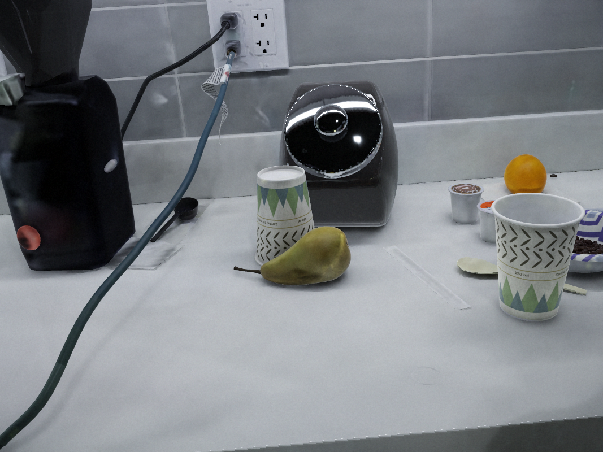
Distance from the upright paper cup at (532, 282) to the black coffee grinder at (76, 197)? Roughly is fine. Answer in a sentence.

The 3D distance between the black coffee grinder at (76, 197) and the upright paper cup at (532, 282) comes to 54 centimeters.

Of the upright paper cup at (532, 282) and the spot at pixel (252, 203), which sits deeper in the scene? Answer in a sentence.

Between the upright paper cup at (532, 282) and the spot at pixel (252, 203), the one lying at greater depth is the spot at pixel (252, 203).

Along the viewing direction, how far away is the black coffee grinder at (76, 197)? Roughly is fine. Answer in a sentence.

Along the camera's viewing axis, the black coffee grinder at (76, 197) is 76 centimeters out.

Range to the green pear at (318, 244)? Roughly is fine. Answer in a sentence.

The camera is separated from the green pear at (318, 244) by 70 centimeters.

